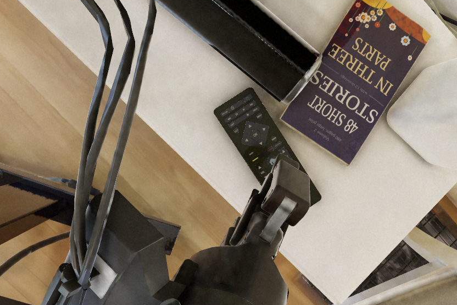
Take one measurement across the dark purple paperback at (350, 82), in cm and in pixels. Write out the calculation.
Physical span ~ 19.1 cm
Edge pixels: (312, 143), (398, 9)
Span in pixels = sqrt((398 - 312)**2 + (143 - 9)**2) = 159 px
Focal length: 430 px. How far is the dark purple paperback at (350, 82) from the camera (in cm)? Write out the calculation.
Distance = focal length * physical span / span in pixels = 430 * 19.1 / 159 = 51.7 cm
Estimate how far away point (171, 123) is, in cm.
51.5
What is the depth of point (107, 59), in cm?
23.6
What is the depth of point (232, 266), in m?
0.263
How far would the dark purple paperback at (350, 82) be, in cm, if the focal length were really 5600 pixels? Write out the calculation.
Distance = focal length * physical span / span in pixels = 5600 * 19.1 / 159 = 672.7 cm
